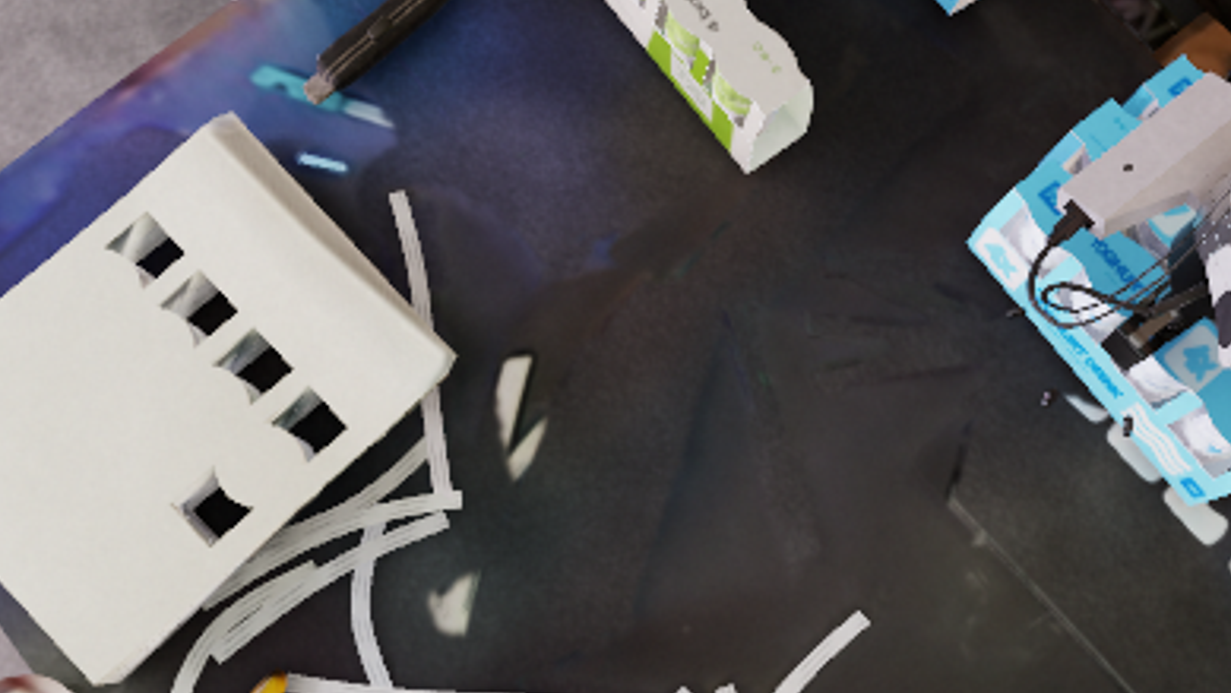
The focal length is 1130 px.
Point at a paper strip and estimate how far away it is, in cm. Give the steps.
Position in the image: (416, 530)
Opposite edges: (209, 651), (441, 512)
Apparent size = √((441 - 209)² + (651 - 512)²) = 270 px
True size ≈ 19.0 cm
Depth = focal length · true size / apparent size = 1130 · 19.0 / 270 = 79.5 cm
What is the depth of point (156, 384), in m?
0.822
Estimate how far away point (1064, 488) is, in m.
0.885
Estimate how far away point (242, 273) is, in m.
0.837
